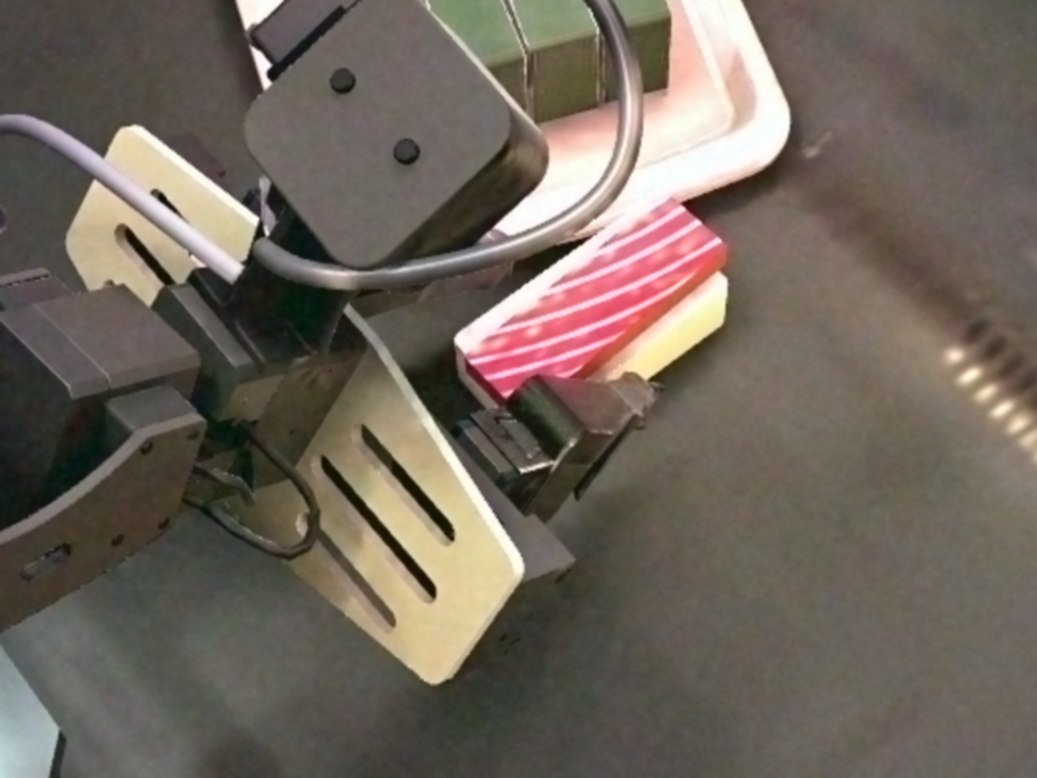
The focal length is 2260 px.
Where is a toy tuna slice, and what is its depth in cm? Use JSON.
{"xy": [569, 320], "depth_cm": 60.4}
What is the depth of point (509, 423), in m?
0.53
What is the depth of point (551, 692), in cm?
58.8
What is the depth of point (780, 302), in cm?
64.3
